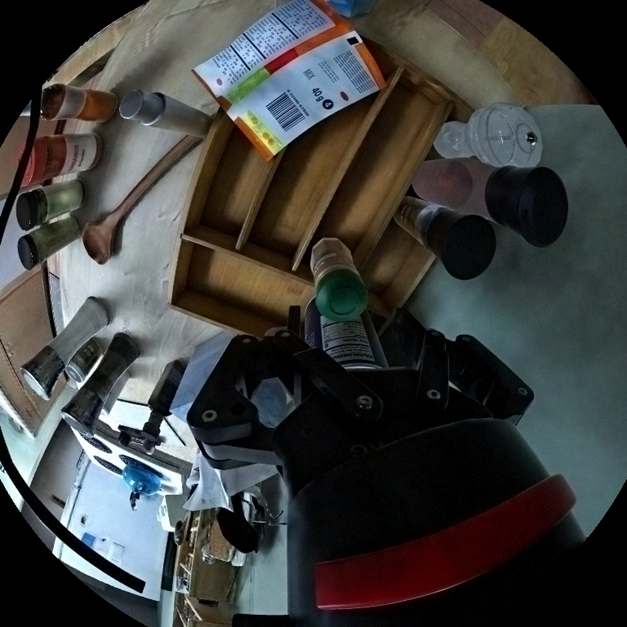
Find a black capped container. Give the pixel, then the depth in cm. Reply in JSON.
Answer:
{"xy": [443, 233], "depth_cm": 14.8}

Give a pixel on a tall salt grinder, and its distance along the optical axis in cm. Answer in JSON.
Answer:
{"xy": [50, 365], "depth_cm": 19.1}

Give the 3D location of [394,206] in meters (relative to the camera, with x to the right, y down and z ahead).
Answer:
(0.081, -0.107, 0.220)

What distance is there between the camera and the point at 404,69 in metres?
0.14

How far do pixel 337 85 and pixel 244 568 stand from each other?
722 mm

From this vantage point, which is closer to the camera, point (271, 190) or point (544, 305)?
point (544, 305)

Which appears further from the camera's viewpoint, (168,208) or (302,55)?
(168,208)

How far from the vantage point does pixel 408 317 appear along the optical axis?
147 millimetres

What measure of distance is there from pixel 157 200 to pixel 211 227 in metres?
0.09

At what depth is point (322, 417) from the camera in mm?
75

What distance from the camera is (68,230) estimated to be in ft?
0.71

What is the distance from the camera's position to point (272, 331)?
13.1 centimetres

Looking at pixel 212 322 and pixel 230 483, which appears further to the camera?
pixel 212 322

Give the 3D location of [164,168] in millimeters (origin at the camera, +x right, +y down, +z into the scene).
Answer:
(-174, -169, 213)

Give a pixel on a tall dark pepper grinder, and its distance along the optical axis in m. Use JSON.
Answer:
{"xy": [125, 349], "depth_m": 0.338}

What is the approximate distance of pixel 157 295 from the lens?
12.39 inches

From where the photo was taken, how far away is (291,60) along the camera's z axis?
0.12m

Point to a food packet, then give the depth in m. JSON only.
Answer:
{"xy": [260, 79], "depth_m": 0.131}

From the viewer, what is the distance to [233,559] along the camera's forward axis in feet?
0.81

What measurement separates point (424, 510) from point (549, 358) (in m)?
0.17

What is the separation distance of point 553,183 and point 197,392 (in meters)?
0.37
